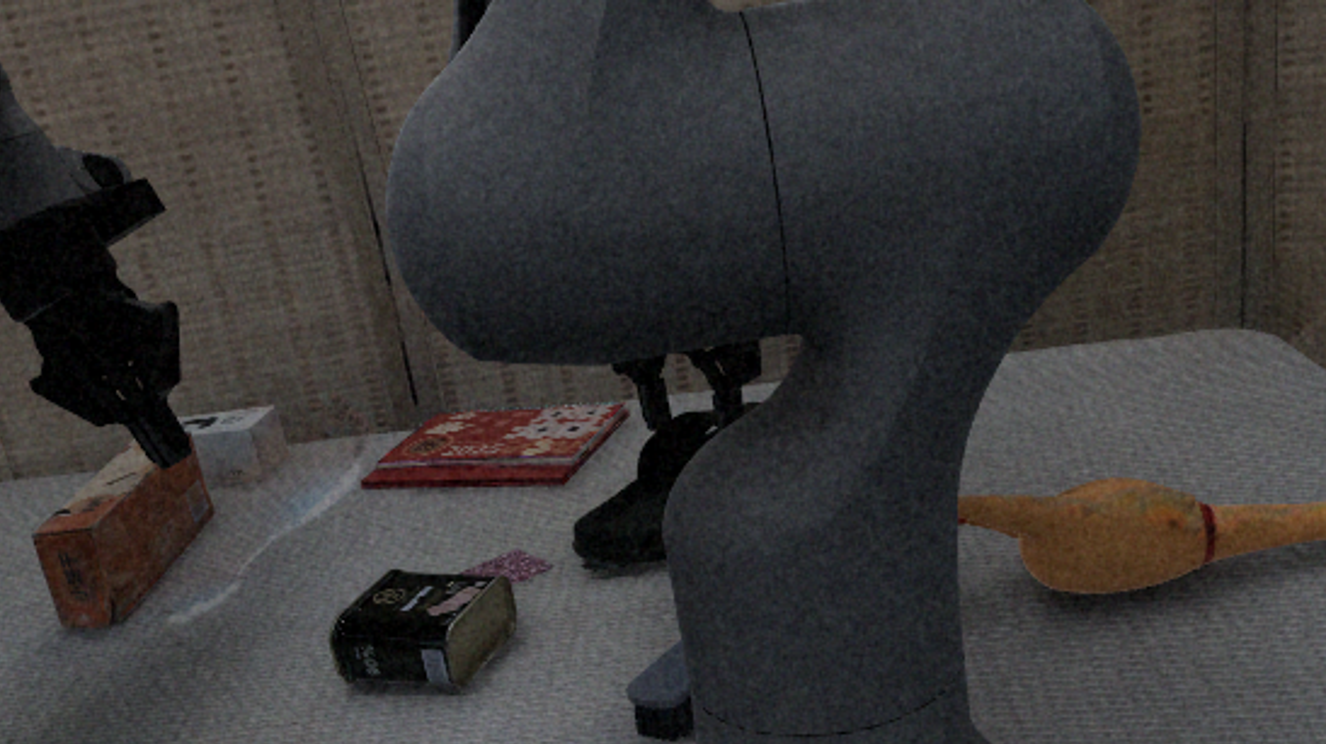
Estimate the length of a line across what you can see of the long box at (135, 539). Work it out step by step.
True size ≈ 9.7 cm
Edges: (83, 487), (167, 570)
Apparent size = √((167 − 83)² + (570 − 487)²) = 118 px
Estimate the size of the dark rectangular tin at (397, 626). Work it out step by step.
True size ≈ 12.6 cm
Edges: (332, 624), (513, 632)
Apparent size = √((513 − 332)² + (632 − 624)²) = 181 px
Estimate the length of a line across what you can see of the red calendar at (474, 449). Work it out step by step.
True size ≈ 22.0 cm
Edges: (385, 454), (603, 442)
Apparent size = √((603 − 385)² + (454 − 442)²) = 218 px
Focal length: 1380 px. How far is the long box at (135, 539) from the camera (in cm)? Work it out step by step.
Depth = focal length × true size / apparent size = 1380 × 9.7 / 118 = 113.4 cm
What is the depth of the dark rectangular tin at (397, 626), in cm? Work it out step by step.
Depth = focal length × true size / apparent size = 1380 × 12.6 / 181 = 96.1 cm
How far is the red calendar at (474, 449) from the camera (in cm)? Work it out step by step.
Depth = focal length × true size / apparent size = 1380 × 22.0 / 218 = 139.3 cm
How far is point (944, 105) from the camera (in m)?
0.423
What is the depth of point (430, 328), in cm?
161.3
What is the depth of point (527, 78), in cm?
42.6
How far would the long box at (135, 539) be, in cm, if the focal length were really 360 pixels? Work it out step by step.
Depth = focal length × true size / apparent size = 360 × 9.7 / 118 = 29.6 cm
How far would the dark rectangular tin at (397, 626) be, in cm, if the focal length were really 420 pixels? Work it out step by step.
Depth = focal length × true size / apparent size = 420 × 12.6 / 181 = 29.2 cm
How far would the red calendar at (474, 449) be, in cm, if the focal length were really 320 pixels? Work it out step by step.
Depth = focal length × true size / apparent size = 320 × 22.0 / 218 = 32.3 cm
